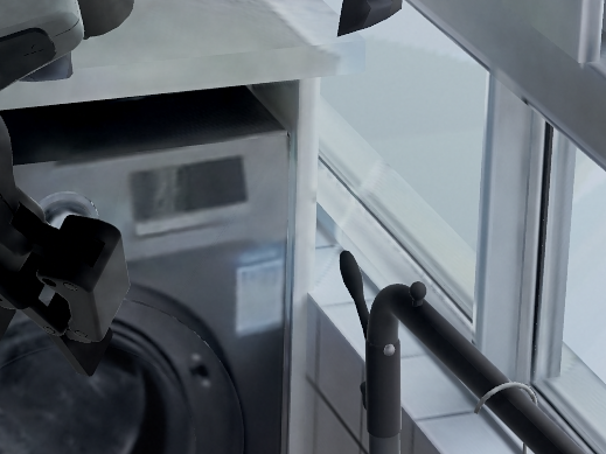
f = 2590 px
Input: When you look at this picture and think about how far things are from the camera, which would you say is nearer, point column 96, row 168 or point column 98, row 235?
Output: point column 98, row 235
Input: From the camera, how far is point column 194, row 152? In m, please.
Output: 3.03
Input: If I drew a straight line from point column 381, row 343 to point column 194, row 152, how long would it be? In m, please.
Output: 1.20
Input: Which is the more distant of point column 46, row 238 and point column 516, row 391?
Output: point column 516, row 391
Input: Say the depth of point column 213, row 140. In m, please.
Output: 3.04
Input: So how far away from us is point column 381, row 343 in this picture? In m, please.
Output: 1.86
